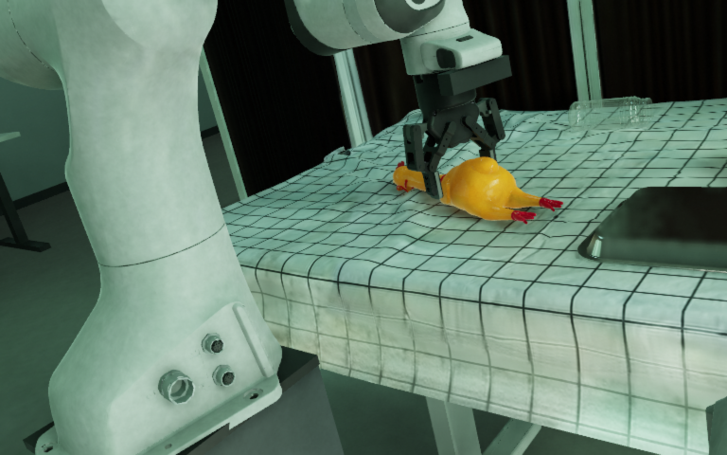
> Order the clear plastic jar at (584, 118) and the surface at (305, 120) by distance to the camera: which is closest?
The clear plastic jar at (584, 118).
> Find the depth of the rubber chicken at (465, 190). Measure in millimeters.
Approx. 845mm.
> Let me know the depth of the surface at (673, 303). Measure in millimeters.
Approx. 559mm.
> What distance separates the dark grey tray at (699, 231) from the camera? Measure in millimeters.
Approx. 630mm.
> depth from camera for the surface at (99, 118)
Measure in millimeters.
Approx. 473mm.
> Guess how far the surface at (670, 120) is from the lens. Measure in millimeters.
Approx. 1068mm.
